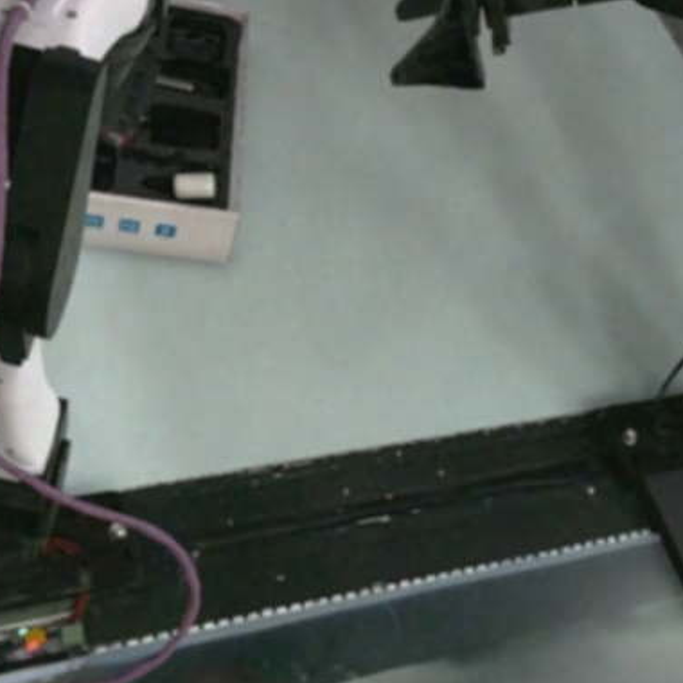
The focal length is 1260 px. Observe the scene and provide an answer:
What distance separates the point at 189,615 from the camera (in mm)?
811

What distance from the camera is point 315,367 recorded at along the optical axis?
106.9cm

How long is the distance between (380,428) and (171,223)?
246 mm

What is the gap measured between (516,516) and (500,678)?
0.474 ft

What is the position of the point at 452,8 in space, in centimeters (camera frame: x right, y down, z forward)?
(8.6, -25.8, 97.9)

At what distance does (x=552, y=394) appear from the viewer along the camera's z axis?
1.110 meters

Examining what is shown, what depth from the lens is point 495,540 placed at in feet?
3.284

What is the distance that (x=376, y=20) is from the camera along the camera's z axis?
1371mm

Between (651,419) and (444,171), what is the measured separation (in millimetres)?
343

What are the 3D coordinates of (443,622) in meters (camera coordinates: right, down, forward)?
(0.077, 0.212, 0.942)

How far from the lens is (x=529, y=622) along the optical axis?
95.8 centimetres

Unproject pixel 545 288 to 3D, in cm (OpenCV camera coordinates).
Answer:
(19.3, -5.0, 118.6)

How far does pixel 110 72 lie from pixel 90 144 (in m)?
0.297

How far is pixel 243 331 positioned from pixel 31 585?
0.300m

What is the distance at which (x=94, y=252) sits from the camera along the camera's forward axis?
3.578 feet

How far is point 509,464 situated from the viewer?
1049mm

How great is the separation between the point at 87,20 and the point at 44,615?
455 mm

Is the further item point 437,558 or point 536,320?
point 536,320

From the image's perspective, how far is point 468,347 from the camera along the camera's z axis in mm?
1121
